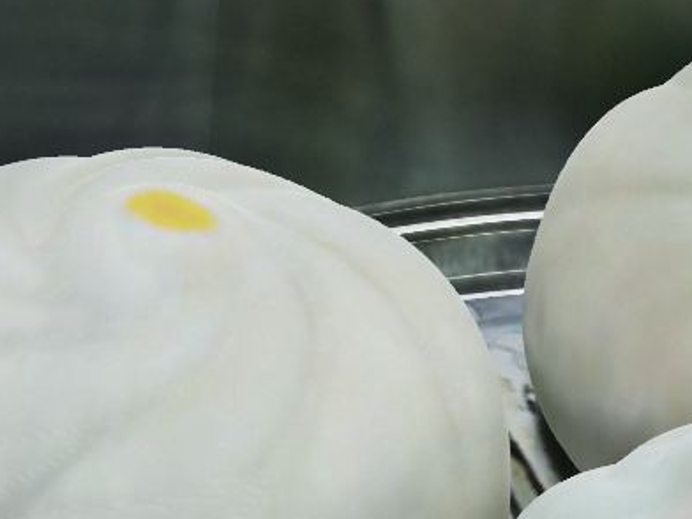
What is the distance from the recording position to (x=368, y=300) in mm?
577

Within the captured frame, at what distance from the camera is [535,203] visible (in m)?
0.666

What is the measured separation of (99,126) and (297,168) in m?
0.033

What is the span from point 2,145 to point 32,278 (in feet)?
0.163

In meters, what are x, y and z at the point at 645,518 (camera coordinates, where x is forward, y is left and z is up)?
(0.541, -0.030, -0.026)

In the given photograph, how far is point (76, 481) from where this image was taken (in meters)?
0.556

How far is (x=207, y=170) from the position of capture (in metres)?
0.592

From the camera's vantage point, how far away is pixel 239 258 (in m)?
0.572

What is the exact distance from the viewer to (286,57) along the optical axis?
0.641m

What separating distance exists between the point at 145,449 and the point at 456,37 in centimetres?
11.0

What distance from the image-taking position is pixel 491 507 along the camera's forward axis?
58.1cm

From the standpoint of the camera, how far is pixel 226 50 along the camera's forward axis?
25.03 inches

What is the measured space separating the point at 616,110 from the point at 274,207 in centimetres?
5.8

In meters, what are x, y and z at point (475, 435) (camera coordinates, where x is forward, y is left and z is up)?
(0.580, -0.014, -0.019)

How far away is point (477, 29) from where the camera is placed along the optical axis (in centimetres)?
65.0

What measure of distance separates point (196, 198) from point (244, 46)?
64 mm

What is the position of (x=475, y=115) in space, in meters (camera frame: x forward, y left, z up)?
(0.657, -0.016, 0.018)
